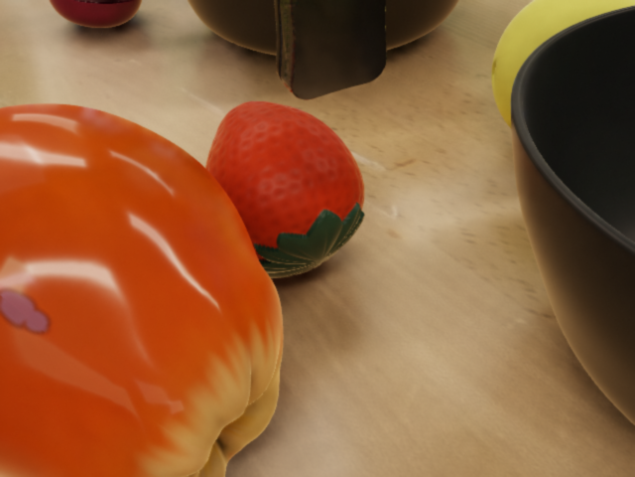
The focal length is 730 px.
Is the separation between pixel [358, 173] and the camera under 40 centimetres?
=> yes
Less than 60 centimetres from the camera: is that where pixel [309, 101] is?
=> yes
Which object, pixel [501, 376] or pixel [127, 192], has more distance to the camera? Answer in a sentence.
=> For pixel [501, 376] versus pixel [127, 192], the deeper object is pixel [501, 376].
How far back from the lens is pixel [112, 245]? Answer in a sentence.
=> Pixel [112, 245] appears at a camera distance of 12.5 centimetres.
